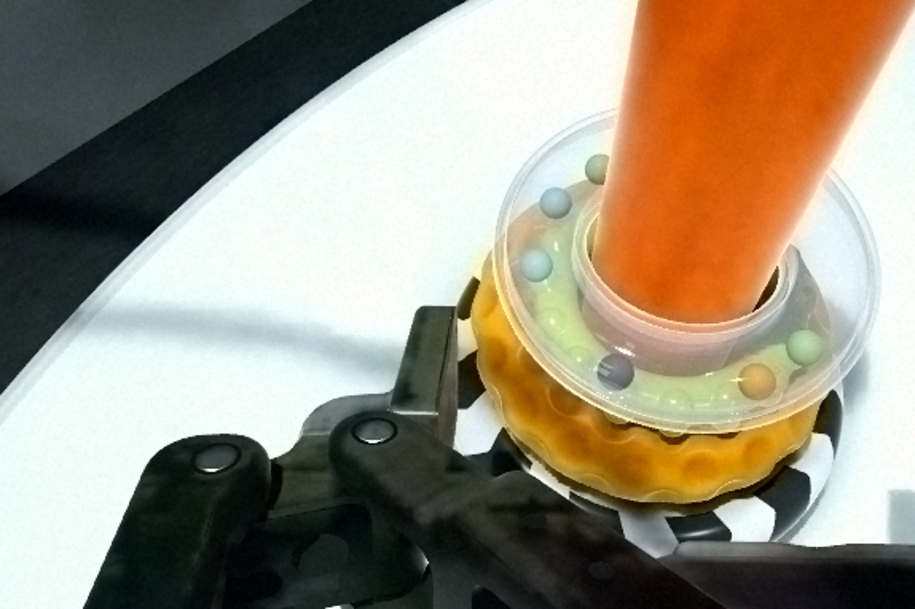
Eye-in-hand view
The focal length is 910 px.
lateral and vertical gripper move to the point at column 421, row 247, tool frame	left: 0.064 m, down: 0.028 m
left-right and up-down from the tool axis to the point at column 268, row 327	left: 0.107 m, down: 0.044 m
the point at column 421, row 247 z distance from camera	0.286 m
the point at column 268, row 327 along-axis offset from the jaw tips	0.085 m
